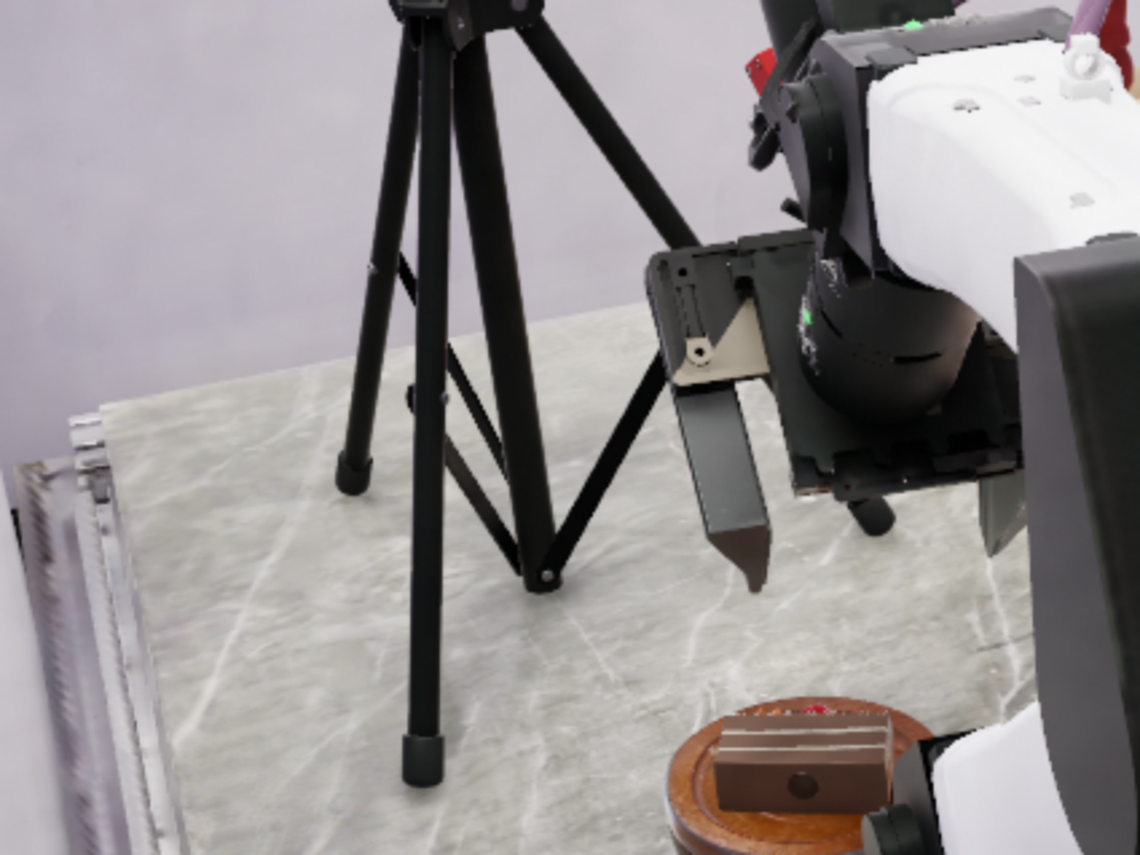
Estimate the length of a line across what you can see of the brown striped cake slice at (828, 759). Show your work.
Actual size ≈ 6.8 cm
Edges: (713, 759), (893, 759)
Apparent size = 893 - 713 = 180 px
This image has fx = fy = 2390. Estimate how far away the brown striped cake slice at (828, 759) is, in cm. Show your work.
Depth = focal length · actual size / apparent size = 2390 · 6.8 / 180 = 90.3 cm
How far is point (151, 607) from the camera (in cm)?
113.6
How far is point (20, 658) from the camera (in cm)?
98.7
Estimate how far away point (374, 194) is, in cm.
137.1
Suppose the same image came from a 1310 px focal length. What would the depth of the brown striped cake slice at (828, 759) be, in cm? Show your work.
Depth = focal length · actual size / apparent size = 1310 · 6.8 / 180 = 49.5 cm
